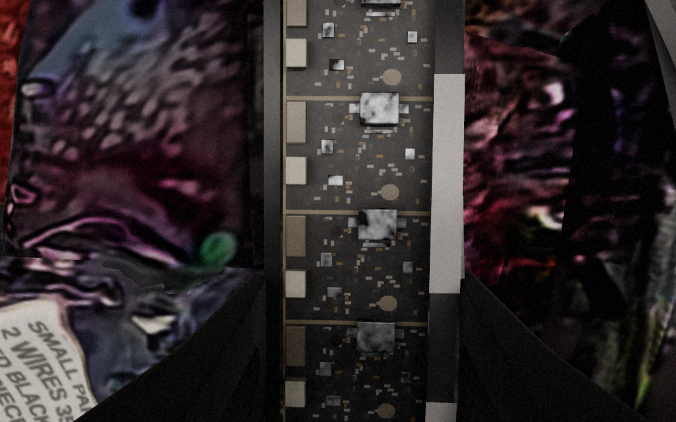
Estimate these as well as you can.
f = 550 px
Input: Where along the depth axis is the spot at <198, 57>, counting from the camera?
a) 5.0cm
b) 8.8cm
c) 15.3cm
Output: c) 15.3cm
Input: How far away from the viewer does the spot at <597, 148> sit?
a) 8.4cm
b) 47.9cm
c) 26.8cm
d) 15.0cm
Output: d) 15.0cm
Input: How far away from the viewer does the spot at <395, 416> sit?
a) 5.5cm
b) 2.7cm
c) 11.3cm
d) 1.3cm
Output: c) 11.3cm
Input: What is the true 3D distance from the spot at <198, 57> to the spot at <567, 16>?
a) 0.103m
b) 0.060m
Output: a) 0.103m
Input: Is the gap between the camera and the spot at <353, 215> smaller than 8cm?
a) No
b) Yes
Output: a) No
